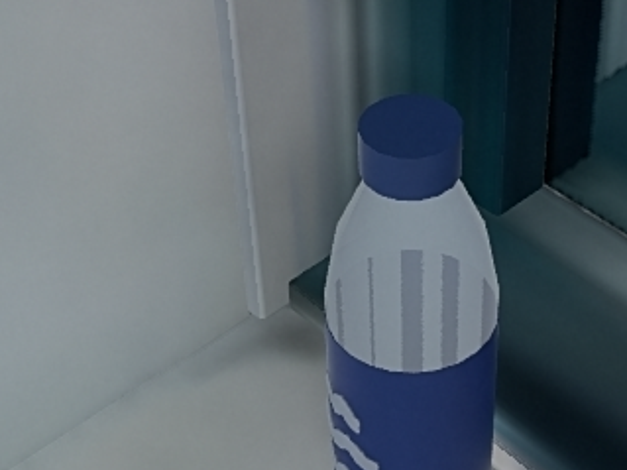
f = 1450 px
the surface at 551,362 depth (cm)	61.4
relative depth the surface at 282,115 wrt the surface at 449,404 (cm)	12.1
the surface at 624,148 depth (from camera) (cm)	64.3
distance from camera to the surface at 284,236 (cm)	64.3
